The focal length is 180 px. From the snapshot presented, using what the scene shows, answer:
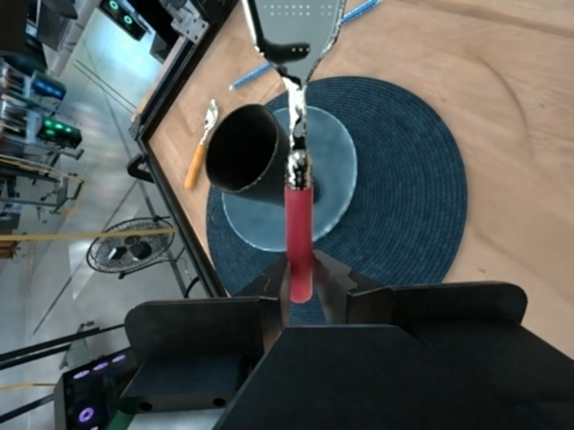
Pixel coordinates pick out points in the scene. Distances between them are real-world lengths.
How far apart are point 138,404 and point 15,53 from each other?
0.052 meters

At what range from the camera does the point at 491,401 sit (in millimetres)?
17

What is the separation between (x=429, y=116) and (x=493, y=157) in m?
0.075

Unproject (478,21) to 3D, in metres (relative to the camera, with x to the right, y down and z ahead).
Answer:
(0.215, -0.217, 0.203)

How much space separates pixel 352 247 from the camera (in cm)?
22.2

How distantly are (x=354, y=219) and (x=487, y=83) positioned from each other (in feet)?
0.640

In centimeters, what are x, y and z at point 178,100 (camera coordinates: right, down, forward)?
(-28.3, -29.7, 47.0)

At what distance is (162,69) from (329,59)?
0.551 metres

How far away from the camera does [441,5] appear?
0.731ft

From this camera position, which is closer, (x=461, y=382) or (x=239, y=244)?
(x=461, y=382)

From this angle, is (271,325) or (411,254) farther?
(411,254)

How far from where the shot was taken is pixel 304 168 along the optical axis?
0.060 m

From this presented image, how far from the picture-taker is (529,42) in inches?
7.13

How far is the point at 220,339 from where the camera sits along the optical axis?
0.128ft

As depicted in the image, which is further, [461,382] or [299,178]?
[299,178]

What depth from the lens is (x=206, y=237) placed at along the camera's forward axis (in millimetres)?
336

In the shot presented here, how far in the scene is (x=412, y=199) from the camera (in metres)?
0.201
